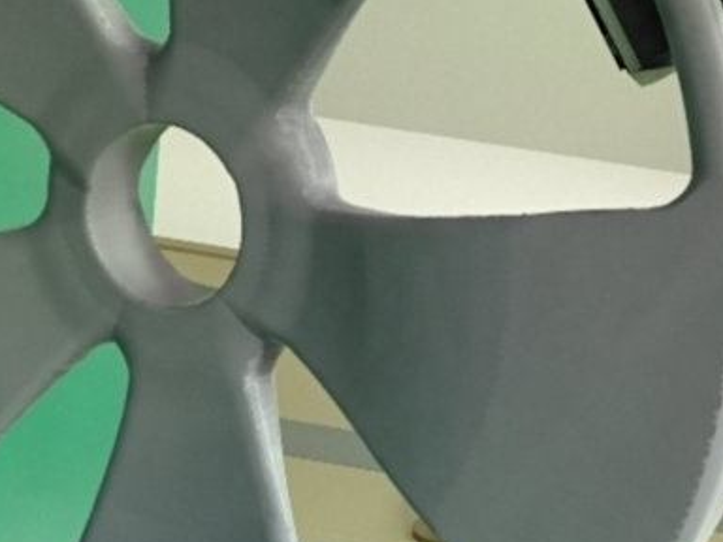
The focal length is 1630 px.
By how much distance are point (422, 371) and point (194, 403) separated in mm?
73

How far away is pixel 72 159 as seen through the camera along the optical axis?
1.310ft

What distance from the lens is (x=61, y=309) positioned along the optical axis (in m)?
0.410

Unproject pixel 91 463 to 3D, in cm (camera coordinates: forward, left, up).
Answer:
(120.1, 19.9, -14.2)

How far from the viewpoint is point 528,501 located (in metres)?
0.340

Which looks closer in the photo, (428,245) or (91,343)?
(428,245)

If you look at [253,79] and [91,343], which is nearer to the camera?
[253,79]

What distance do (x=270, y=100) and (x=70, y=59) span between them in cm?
5.5

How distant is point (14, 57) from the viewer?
0.398 meters

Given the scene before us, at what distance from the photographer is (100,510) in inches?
16.03

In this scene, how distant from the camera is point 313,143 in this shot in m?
0.379

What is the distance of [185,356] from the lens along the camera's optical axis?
39.5 cm

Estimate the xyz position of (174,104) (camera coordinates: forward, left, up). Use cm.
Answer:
(38.2, 4.4, 3.9)

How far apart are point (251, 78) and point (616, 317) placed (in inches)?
4.12

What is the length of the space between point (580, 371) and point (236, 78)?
0.352 ft

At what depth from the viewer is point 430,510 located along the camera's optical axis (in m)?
0.352

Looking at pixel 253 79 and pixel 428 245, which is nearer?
pixel 428 245
